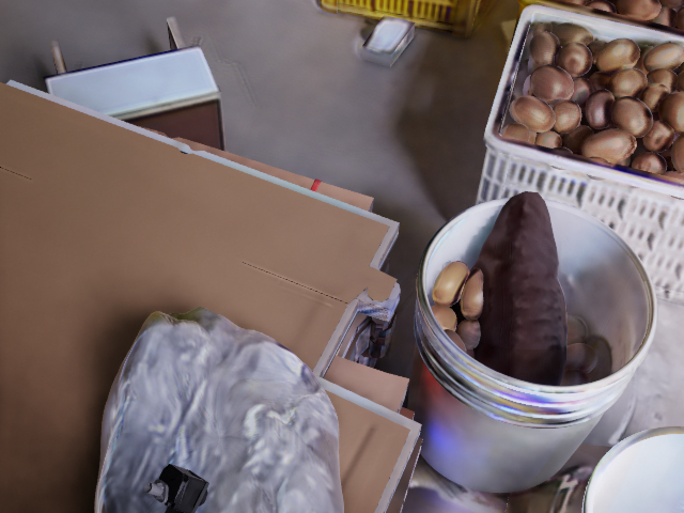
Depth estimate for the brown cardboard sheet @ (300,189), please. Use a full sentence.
Seen from the camera, the brown cardboard sheet @ (300,189) lies at a depth of 131 centimeters.
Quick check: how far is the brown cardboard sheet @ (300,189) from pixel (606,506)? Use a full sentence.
The direct distance between the brown cardboard sheet @ (300,189) and pixel (606,506) works out to 61 centimeters.
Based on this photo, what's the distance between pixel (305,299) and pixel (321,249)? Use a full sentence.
Between pixel (305,299) and pixel (321,249), the distance is 8 centimeters.
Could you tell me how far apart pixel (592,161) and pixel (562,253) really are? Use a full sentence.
The distance separating pixel (592,161) and pixel (562,253) is roughly 17 centimeters.
